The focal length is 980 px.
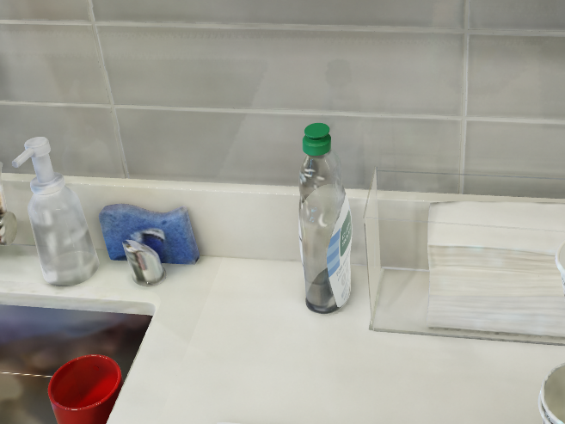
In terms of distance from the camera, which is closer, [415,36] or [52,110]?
[415,36]

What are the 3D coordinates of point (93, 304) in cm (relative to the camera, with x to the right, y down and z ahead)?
(-22.9, 11.2, 119.9)

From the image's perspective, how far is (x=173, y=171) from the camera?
3.892 ft

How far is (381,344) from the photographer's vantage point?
42.63 inches

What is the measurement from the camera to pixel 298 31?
104.2 centimetres

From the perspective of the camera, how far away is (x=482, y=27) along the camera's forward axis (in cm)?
99.6

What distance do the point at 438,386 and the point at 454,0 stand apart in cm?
39.9

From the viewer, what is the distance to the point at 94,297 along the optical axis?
3.913 feet

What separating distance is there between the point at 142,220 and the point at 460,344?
1.354 feet

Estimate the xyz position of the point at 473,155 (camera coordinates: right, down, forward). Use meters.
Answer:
(0.213, -0.063, 1.087)

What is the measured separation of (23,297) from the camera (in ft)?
3.984

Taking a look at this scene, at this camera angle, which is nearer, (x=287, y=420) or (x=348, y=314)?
(x=287, y=420)

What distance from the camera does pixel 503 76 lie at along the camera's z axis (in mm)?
1023

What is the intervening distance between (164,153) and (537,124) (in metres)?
0.434

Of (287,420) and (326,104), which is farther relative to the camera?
(326,104)

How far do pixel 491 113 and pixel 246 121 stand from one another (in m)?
0.276

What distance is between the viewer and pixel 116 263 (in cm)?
124.2
